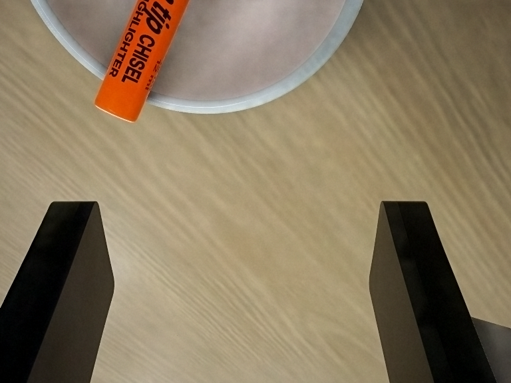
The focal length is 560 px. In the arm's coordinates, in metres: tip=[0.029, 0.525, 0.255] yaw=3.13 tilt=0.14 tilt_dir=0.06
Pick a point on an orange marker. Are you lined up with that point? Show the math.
Orange marker: pixel (134, 75)
Where the gripper would land: above the image
Error right in the image ≈ -0.059 m
Error up in the image ≈ -0.026 m
Image right, in the arm's axes = (cos(yaw), sin(yaw)) = (cos(3.13), sin(3.13)) = (-1.000, 0.012)
Image up, in the arm's axes = (-sin(yaw), cos(yaw)) = (-0.012, -1.000)
Move = error right × image right + error up × image up = -0.059 × (-1.000, 0.012) + (-0.026) × (-0.012, -1.000) = (0.059, 0.025) m
Goal = tip + move = (0.029, 0.525) + (0.059, 0.025) = (0.088, 0.550) m
Length of the move = √(0.059² + 0.025²) = 0.064 m
Lined up (within 0.02 m)? 0.064 ≥ 0.02, so no
